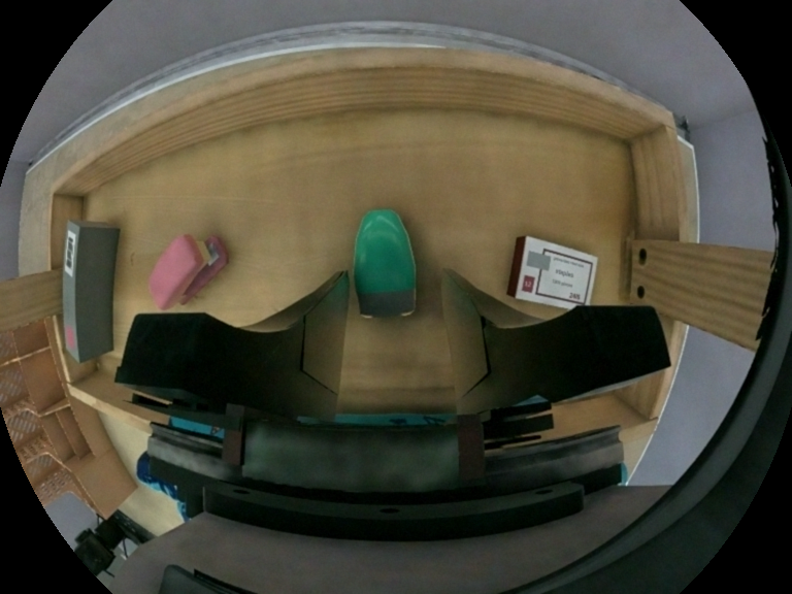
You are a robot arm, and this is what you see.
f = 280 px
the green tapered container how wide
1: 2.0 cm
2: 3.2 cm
2
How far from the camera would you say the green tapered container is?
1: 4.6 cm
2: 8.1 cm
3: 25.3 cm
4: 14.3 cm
4
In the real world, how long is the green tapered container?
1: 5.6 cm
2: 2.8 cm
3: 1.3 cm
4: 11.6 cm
1
